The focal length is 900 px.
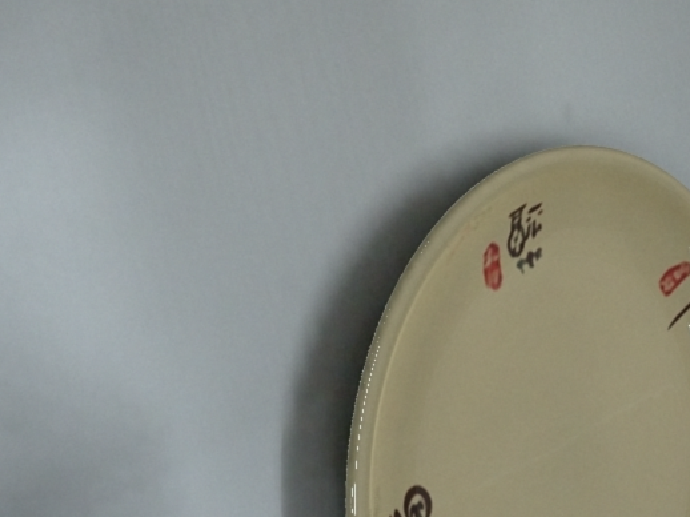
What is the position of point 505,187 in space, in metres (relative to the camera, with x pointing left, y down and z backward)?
(-0.035, -0.015, -0.193)

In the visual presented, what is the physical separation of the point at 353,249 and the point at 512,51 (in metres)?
0.070

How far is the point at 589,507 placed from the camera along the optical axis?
8.71 inches

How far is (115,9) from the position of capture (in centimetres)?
16.5

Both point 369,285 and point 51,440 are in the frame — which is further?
point 369,285

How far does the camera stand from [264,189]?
181mm

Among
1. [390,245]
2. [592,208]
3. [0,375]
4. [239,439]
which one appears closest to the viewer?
[0,375]

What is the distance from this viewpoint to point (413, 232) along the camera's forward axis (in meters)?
0.201

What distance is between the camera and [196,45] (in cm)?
17.4

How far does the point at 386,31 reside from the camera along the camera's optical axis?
20.0 centimetres

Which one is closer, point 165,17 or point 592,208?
point 165,17

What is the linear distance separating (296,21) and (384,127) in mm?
30

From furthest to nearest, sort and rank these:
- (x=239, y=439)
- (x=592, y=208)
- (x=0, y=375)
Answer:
(x=592, y=208) → (x=239, y=439) → (x=0, y=375)

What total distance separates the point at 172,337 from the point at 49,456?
0.096ft

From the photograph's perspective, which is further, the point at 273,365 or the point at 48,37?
the point at 273,365

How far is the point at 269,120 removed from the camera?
18.2 cm

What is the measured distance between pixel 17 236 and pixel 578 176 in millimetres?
125

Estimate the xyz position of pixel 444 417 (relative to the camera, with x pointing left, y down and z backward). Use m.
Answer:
(-0.022, 0.035, -0.196)

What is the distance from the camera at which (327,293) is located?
7.38 inches

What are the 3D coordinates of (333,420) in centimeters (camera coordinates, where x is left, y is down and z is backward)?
(0.2, 3.4, -18.7)

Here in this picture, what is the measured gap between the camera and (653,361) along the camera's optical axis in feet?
0.782
